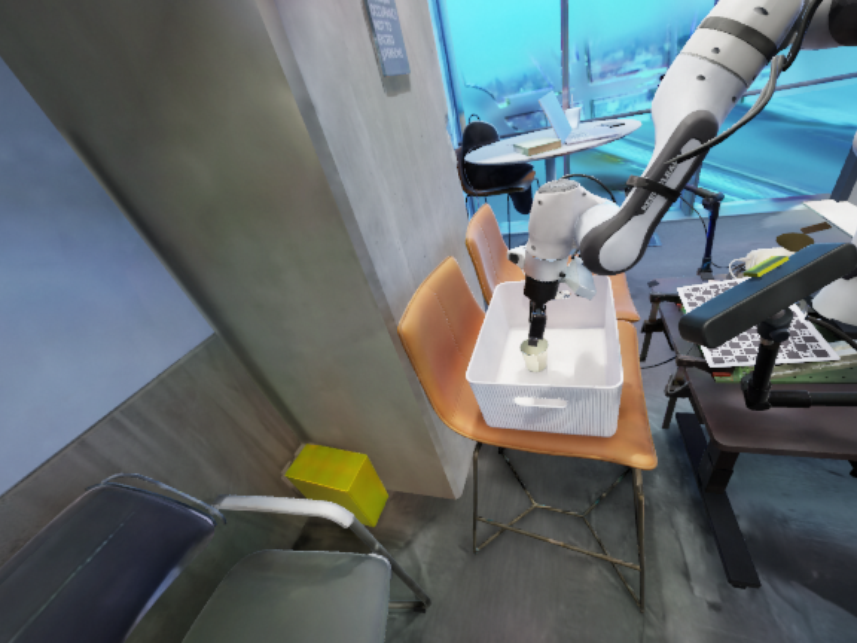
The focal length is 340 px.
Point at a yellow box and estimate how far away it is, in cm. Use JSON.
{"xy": [334, 469], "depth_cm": 125.2}
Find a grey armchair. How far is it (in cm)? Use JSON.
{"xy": [143, 548], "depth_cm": 71.7}
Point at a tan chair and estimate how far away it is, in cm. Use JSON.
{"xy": [438, 338], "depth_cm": 79.9}
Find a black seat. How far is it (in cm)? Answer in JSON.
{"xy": [490, 192], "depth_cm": 225.6}
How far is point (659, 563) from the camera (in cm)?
107.3
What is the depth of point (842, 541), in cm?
102.7
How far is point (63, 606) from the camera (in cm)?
61.5
